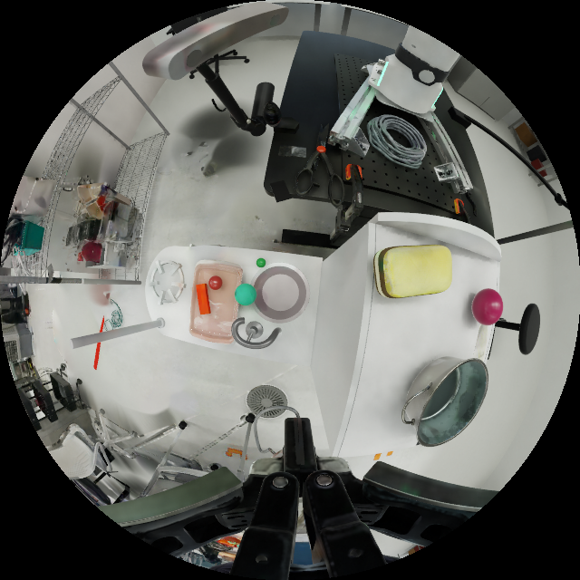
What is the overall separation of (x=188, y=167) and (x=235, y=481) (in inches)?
59.21

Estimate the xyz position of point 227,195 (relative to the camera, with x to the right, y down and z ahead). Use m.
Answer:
(-0.372, -0.559, 1.053)

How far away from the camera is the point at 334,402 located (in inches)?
9.82

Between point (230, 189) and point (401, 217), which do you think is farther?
point (230, 189)

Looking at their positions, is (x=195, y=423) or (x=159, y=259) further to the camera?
(x=195, y=423)

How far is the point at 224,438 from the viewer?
1060 millimetres

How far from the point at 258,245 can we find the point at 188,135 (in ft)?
3.62

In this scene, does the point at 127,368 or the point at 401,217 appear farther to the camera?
the point at 127,368

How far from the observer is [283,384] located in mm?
1053

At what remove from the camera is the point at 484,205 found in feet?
1.06

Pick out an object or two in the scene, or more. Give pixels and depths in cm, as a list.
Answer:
- silver metal pot (430, 396): 14.7 cm
- grey cable (412, 132): 29.8 cm
- white curved panel (440, 226): 16.1 cm

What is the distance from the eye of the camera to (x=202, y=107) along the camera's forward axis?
41.47 inches

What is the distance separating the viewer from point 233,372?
1056 millimetres

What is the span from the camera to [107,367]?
107.3 centimetres

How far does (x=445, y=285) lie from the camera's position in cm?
15.5

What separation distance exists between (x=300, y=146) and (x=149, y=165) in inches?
58.23

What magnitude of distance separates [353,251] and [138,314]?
1.38 metres

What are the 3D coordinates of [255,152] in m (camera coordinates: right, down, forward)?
(-0.221, -0.869, 1.050)
